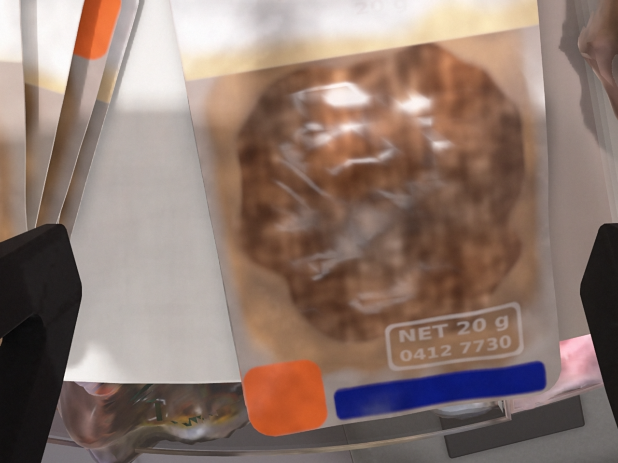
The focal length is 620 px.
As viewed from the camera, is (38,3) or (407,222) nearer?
(38,3)

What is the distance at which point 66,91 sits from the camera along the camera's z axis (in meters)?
0.141

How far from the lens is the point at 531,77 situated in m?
0.141

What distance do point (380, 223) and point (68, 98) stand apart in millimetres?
77

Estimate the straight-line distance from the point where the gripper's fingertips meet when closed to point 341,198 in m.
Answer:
0.046

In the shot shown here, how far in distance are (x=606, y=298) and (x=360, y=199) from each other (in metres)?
0.063

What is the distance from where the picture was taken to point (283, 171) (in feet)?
0.467

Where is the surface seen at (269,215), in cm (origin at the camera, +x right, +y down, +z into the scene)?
(-0.9, -0.4, 14.4)

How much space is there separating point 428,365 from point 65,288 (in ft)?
0.309

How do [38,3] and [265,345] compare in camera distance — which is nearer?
[38,3]

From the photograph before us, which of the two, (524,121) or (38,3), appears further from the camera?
(524,121)

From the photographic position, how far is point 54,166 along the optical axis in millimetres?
145

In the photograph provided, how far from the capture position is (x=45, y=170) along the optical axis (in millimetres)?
128

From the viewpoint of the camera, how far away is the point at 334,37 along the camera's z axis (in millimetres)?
139

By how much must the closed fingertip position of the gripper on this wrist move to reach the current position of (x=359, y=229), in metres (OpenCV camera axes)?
(0.008, -0.004, 0.046)

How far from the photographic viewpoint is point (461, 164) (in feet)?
0.468

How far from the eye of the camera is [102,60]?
13.9 cm

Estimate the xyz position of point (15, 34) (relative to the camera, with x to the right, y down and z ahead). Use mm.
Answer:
(-54, -36, 115)

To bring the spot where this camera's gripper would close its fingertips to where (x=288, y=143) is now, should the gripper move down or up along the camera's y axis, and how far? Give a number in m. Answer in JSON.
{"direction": "up", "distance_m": 0.024}

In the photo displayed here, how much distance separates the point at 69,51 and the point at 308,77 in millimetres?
49

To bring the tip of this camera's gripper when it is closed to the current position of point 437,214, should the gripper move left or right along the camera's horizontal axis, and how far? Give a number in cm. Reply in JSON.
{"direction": "right", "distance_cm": 2.6}

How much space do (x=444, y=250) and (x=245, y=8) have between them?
7.1 cm

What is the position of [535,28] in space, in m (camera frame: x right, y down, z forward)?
(0.050, -0.045, 0.138)

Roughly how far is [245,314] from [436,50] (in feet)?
0.251

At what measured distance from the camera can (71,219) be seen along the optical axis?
163mm
